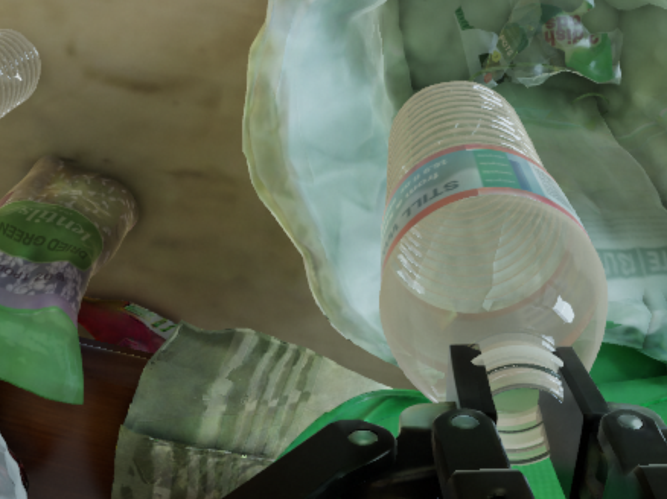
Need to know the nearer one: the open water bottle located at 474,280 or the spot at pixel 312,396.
The open water bottle located at 474,280
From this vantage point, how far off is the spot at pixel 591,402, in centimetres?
13.6 cm
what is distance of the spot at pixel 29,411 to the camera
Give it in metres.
0.458 m
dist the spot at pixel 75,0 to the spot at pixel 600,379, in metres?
0.423 m
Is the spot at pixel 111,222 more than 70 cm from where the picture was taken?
No
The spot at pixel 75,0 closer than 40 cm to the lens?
No
